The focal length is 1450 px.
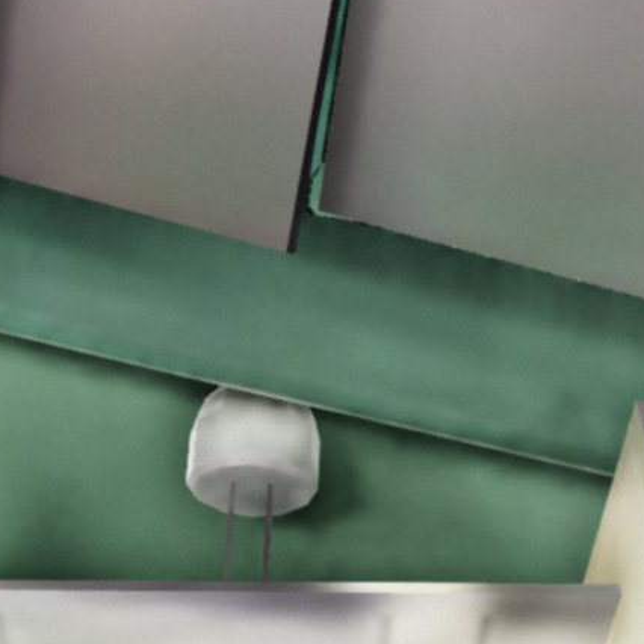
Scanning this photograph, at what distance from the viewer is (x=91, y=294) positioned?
12.9cm

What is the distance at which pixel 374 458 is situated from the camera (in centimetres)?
15.1

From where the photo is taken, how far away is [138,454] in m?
0.150

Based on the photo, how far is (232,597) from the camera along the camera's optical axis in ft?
0.412

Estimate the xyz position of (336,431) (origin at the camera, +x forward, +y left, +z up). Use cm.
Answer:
(15.1, -0.1, -1.2)

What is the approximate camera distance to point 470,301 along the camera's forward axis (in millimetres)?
130

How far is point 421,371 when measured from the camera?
13.1 centimetres

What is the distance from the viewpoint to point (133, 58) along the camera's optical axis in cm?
8.5

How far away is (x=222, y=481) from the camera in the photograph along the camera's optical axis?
0.456 feet

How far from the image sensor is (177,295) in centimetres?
12.9

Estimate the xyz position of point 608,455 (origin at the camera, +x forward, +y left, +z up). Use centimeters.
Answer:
(13.3, -2.6, -1.2)
